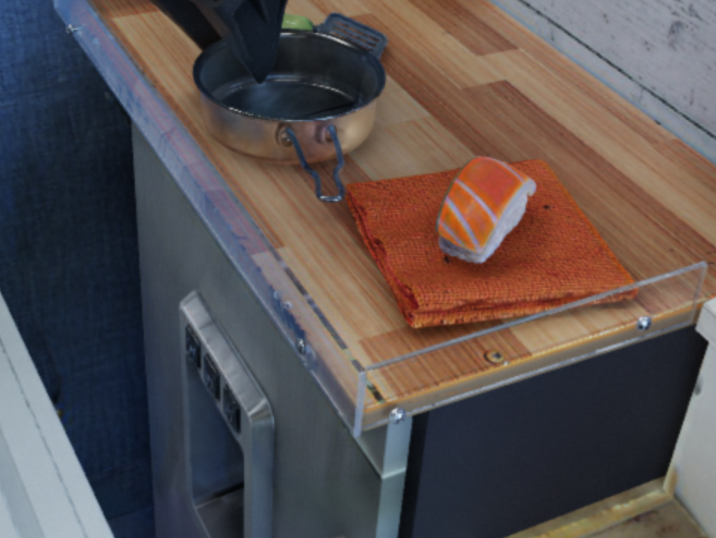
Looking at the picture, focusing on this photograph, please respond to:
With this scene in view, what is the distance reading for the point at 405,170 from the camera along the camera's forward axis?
0.570m

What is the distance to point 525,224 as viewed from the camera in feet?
1.723

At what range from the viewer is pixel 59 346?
0.951m

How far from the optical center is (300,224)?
0.527m

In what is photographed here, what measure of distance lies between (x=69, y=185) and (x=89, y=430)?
264mm

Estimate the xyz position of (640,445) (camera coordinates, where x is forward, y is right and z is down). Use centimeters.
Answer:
(55.3, 13.5, 8.4)

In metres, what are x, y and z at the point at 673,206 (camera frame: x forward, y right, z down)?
(0.558, 0.153, -0.031)

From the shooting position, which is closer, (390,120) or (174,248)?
(390,120)

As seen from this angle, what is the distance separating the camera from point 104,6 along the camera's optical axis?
0.700 metres

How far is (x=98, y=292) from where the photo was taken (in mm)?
938

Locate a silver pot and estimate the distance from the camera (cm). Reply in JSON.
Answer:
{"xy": [328, 102], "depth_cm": 61.8}

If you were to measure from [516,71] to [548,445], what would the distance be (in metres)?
0.243

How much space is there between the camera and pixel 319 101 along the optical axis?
0.618 m

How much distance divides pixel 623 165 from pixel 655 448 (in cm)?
14.2

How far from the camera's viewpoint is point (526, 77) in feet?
2.154

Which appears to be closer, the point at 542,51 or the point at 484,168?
the point at 484,168

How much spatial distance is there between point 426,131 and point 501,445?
7.24 inches

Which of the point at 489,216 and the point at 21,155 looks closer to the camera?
the point at 489,216
